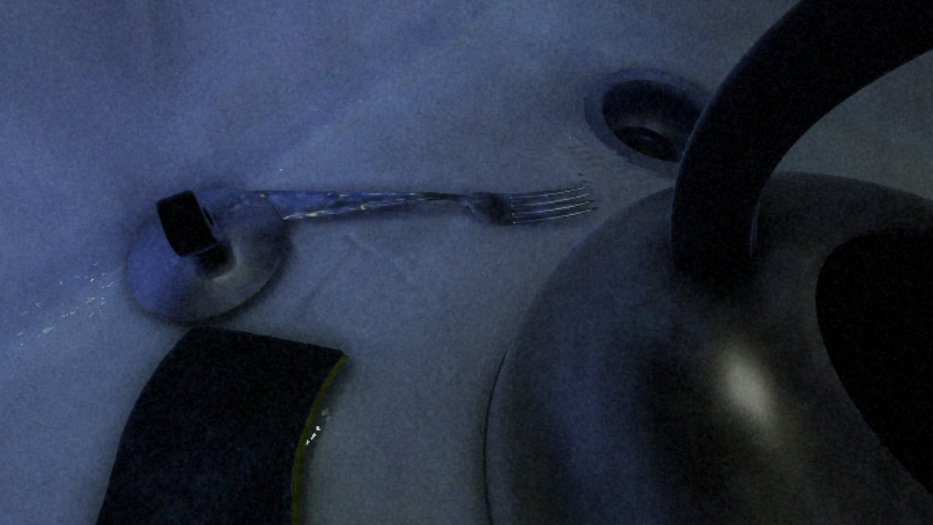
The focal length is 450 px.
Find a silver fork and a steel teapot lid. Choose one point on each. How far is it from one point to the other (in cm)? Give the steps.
Silver fork: pixel (346, 202), depth ≈ 25.7 cm
Steel teapot lid: pixel (242, 246), depth ≈ 22.7 cm
Difference in the image plane ≈ 5.0 cm
Depth difference = 25.7 - 22.7 = 3.0 cm
Total distance = √(difference in the image plane² + depth difference²) = √(5.0² + 3.0²) = 5.8 cm
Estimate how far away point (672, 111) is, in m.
0.372
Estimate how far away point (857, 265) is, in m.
0.195
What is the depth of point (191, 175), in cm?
25.6
